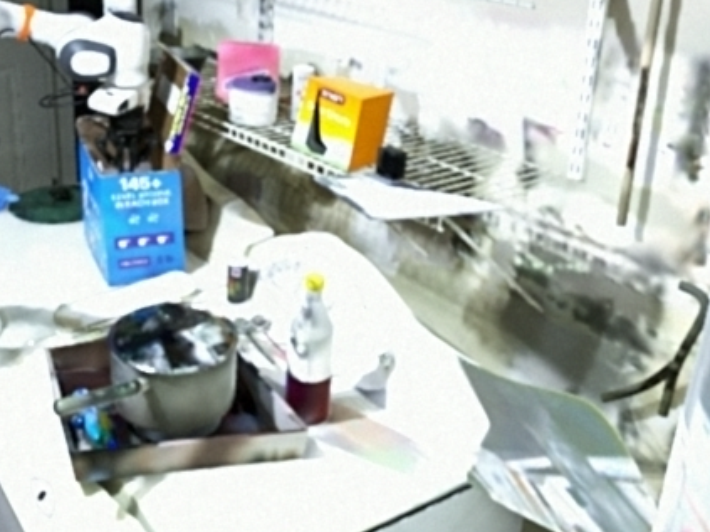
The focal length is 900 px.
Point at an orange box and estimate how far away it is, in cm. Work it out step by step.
Position in the image: (333, 136)
Endpoints: (331, 164), (354, 80)
Span in pixels = sqrt((354 - 331)^2 + (164 - 80)^2) = 87 px
Real span ≈ 16.8 cm
Distance = focal length * real span / span in pixels = 900 * 16.8 / 87 = 173.8 cm
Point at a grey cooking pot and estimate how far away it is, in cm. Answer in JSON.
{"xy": [183, 391], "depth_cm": 128.4}
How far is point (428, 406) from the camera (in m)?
1.388
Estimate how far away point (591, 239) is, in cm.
161.5
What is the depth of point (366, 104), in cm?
155.2
